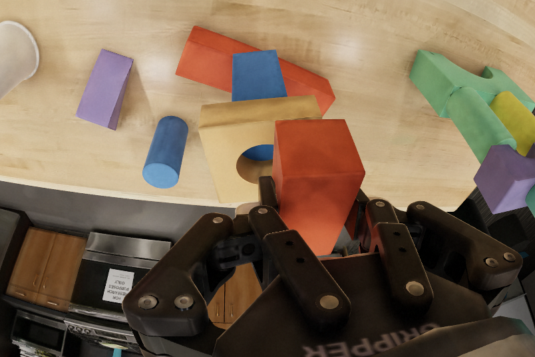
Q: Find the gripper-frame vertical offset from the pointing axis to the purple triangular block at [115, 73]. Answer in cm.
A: up: 6.2
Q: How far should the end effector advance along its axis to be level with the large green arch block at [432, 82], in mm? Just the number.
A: 107
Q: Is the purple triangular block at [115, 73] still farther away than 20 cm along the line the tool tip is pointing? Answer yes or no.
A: no
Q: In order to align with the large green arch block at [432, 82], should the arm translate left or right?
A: right
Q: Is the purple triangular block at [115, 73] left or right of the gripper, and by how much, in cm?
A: left: 16.4
